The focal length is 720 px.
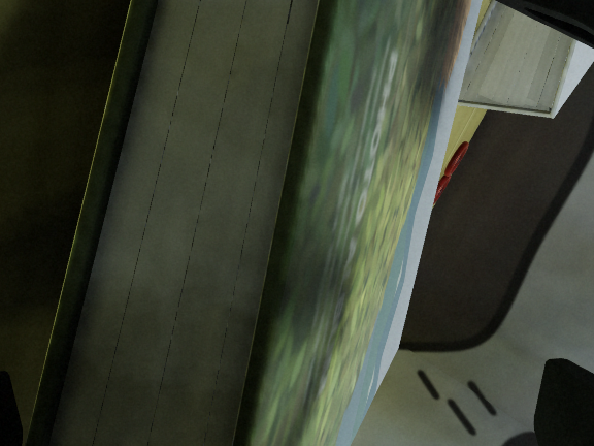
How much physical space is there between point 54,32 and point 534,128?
1.673ft

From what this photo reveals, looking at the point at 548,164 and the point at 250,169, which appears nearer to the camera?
the point at 250,169

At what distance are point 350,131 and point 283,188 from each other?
1.8 cm

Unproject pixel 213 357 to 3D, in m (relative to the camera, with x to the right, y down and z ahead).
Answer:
(-0.009, 0.015, 0.082)

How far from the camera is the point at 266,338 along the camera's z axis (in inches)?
3.06

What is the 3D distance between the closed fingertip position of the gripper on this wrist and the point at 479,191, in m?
0.51

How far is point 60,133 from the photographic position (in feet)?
0.34

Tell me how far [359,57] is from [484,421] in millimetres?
523

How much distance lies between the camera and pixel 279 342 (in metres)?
0.08

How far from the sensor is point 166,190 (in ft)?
0.27

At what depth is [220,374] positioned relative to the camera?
8.2 cm

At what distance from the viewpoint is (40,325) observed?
129 mm

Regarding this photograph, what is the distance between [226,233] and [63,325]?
2.4 centimetres

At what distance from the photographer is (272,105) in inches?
2.99

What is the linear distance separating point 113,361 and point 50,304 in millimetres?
47

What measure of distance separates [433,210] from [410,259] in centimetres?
41.8

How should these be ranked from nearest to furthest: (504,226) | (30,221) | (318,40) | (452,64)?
(318,40) → (30,221) → (452,64) → (504,226)

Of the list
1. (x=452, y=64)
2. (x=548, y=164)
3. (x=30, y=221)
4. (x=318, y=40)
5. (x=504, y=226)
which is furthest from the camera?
(x=504, y=226)

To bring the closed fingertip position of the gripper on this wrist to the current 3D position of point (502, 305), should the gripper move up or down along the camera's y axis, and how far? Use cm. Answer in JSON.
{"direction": "down", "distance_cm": 4.1}

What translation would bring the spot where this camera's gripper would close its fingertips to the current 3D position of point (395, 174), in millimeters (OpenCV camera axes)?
(22, -37, 24)

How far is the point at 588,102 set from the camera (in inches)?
20.56

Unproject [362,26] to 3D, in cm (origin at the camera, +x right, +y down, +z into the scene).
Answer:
(0.7, -2.2, 8.2)

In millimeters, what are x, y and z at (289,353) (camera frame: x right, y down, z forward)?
(-1, 16, 87)

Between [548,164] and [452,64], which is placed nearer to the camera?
[452,64]

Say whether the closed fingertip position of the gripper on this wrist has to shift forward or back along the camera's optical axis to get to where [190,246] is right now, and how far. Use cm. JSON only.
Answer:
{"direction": "back", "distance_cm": 3.4}

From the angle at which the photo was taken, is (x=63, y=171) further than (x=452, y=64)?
No

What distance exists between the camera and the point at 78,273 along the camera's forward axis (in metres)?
0.08
